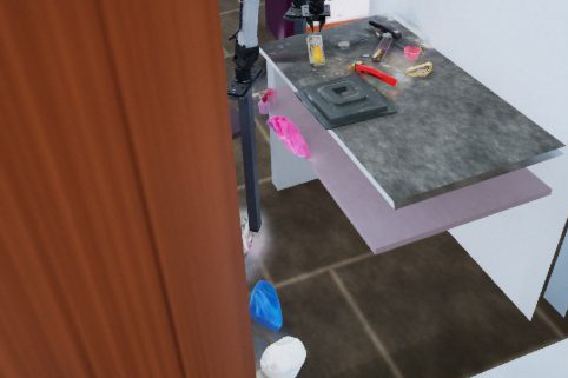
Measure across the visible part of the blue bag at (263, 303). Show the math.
Actual size ≈ 17.8 cm
Opposite edges: (259, 281), (269, 328)
Size in pixels = sqrt((269 - 259)^2 + (328 - 281)^2) = 48 px
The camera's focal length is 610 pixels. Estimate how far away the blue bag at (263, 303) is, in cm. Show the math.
Distance from the camera = focal length * actual size / size in pixels = 610 * 17.8 / 48 = 226.2 cm
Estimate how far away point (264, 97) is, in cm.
237.3
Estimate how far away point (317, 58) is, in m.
2.250
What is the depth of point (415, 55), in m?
2.240
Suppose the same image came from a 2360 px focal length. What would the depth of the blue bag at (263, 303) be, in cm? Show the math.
Distance from the camera = focal length * actual size / size in pixels = 2360 * 17.8 / 48 = 875.2 cm
